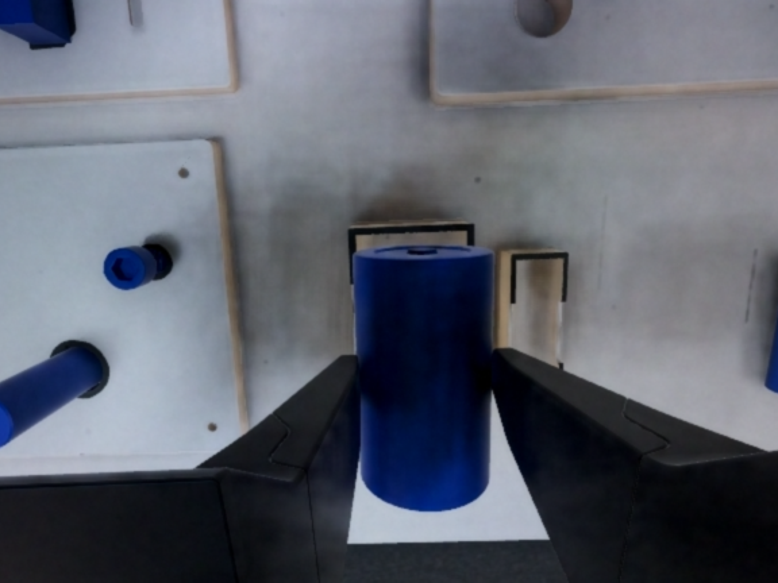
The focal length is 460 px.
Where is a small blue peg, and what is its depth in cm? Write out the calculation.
Position in the image: (122, 263)
Edges: (104, 267), (164, 267)
Size in pixels = 164 - 104 = 60 px
True size ~ 2.0 cm
Depth = focal length * true size / size in pixels = 460 * 2.0 / 60 = 15.3 cm
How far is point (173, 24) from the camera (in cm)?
14.1
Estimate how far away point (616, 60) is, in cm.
13.6
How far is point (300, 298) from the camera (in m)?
0.166
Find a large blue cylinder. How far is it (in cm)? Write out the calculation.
Position in the image: (403, 355)
Edges: (423, 244), (423, 511)
Size in pixels = 511 - 244 = 267 px
True size ~ 6.0 cm
Depth = focal length * true size / size in pixels = 460 * 6.0 / 267 = 10.3 cm
